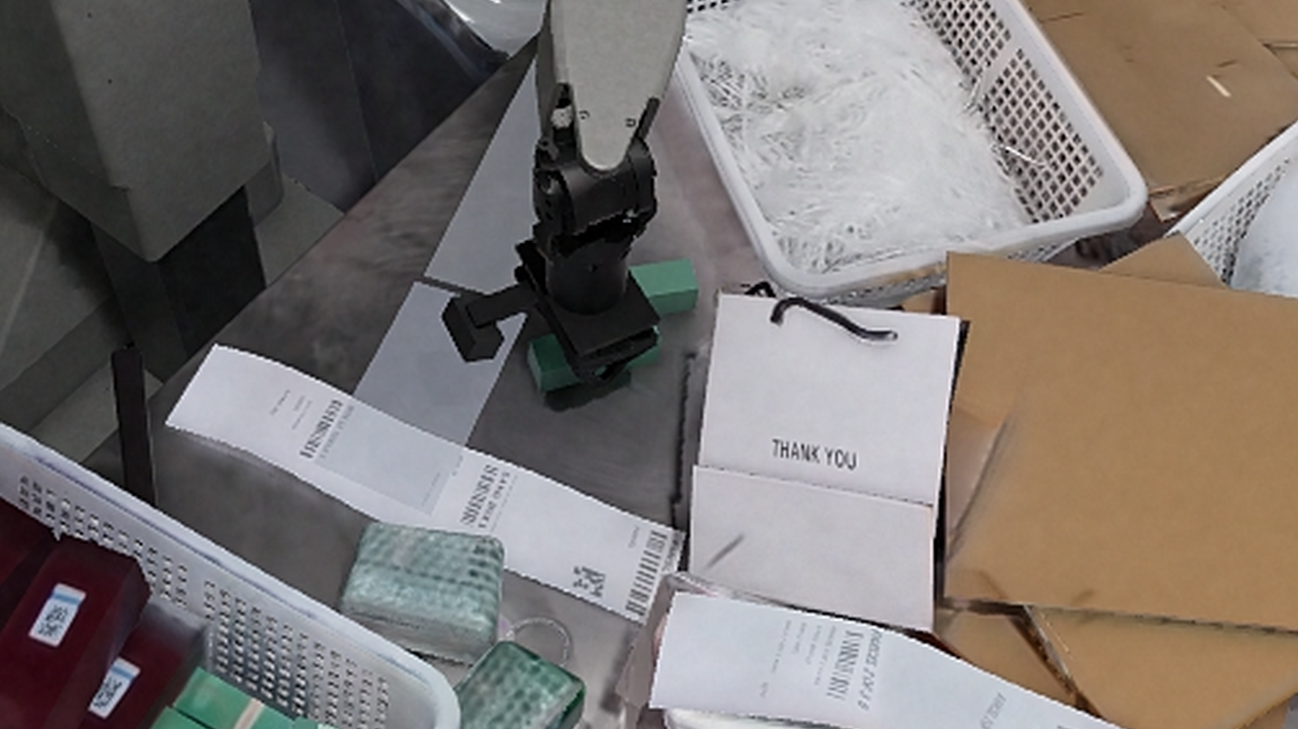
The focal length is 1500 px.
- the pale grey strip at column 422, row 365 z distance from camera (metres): 1.162
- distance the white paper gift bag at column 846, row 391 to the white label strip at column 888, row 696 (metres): 0.202
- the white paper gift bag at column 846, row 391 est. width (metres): 0.165
